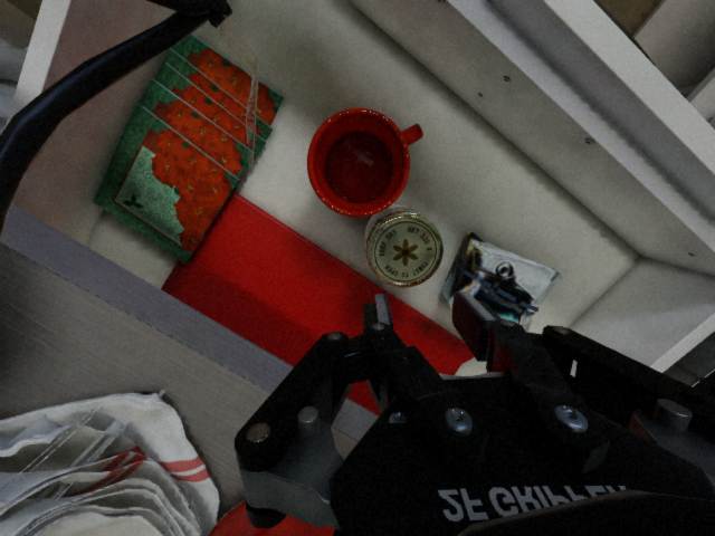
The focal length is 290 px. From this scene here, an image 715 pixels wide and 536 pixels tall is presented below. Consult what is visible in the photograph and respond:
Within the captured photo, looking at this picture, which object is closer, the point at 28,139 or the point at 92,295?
the point at 28,139

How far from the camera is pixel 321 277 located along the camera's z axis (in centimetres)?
36.3

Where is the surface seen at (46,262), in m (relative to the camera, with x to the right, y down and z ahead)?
(-0.202, -0.003, 0.187)

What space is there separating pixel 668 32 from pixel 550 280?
3.487 feet

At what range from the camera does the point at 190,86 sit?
30.5 cm

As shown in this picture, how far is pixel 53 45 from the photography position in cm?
20.9

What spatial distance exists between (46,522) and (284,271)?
25.7 centimetres

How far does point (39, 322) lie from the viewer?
19.5 centimetres

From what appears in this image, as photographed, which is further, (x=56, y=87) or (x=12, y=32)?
(x=12, y=32)

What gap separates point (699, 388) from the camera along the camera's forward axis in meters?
0.337

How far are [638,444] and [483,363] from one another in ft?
1.225

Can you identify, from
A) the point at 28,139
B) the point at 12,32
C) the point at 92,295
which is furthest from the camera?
the point at 12,32

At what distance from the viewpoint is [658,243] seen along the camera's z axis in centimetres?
30.6

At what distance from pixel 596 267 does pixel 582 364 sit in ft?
1.143

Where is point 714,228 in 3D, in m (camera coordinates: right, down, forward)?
(0.306, -0.034, 0.246)

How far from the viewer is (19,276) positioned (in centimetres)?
18.5

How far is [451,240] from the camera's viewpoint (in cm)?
35.8
